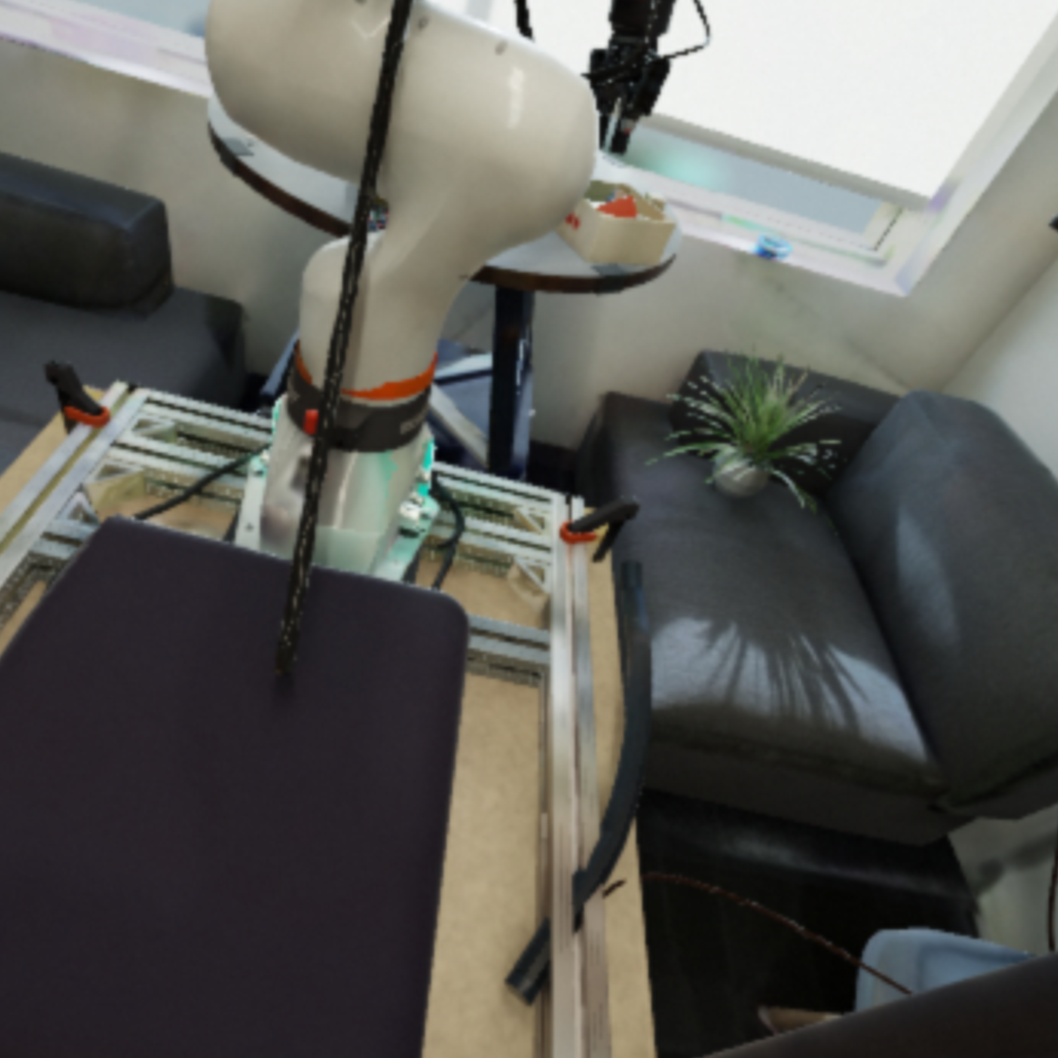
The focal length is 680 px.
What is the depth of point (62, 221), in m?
1.545
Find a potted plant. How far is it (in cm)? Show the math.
Location: (769, 402)
Edge pixels: (738, 497), (759, 370)
Size in pixels = √((759 − 738)² + (497 − 370)²) = 129 px
Real size ≈ 32.0 cm
Depth = focal length × real size / size in pixels = 680 × 32.0 / 129 = 168.7 cm
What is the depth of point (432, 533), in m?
0.663
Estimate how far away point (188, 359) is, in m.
1.689
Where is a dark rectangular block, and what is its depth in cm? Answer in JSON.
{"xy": [160, 821], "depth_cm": 34.1}
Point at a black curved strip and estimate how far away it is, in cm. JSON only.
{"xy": [613, 845], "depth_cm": 48.8}
